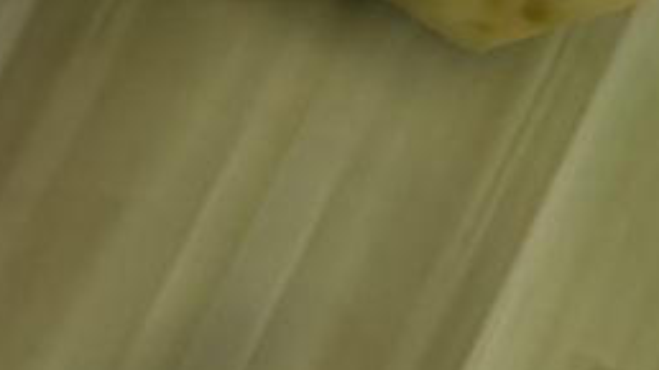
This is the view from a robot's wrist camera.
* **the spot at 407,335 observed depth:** 202 millimetres.
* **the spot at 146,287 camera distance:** 179 millimetres.
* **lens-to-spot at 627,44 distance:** 224 millimetres.
